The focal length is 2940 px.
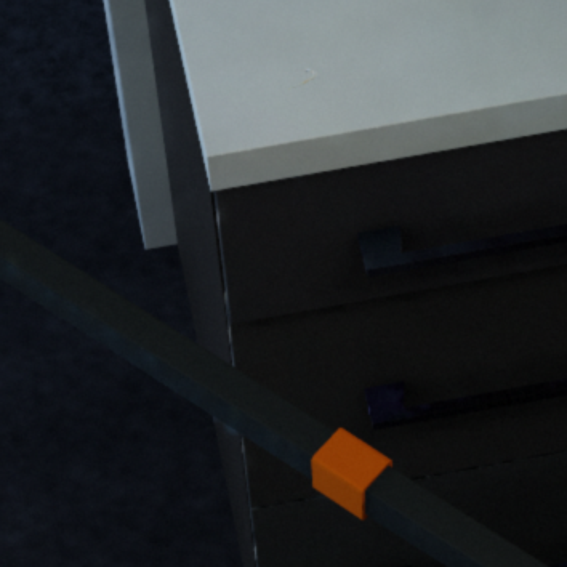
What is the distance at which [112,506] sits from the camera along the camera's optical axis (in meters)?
2.970

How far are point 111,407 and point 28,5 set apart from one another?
1.919 feet

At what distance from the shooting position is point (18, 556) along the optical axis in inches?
115.76

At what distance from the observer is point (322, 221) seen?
86.77 inches

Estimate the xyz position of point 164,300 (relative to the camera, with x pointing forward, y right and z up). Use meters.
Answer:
(3.126, -0.127, -0.018)

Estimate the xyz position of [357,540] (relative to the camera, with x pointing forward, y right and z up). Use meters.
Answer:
(2.590, 0.066, -0.226)

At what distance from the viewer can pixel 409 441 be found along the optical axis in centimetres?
248.3

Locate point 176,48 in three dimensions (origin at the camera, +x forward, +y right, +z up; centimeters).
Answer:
(234.4, -8.5, 18.7)

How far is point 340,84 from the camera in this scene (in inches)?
84.56

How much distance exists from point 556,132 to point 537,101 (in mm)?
48

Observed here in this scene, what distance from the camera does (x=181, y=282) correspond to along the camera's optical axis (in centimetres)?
313.9

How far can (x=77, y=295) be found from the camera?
1687mm

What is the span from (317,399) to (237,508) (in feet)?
1.325

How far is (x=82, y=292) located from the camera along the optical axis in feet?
5.540

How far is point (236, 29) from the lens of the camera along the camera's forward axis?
7.173ft
